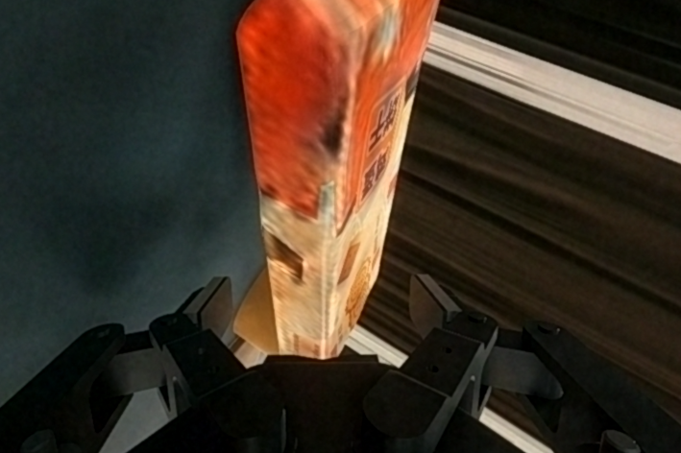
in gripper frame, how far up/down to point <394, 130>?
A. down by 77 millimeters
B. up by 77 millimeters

B

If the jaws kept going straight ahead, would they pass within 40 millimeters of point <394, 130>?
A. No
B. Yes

A

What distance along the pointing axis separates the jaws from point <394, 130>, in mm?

13 millimeters

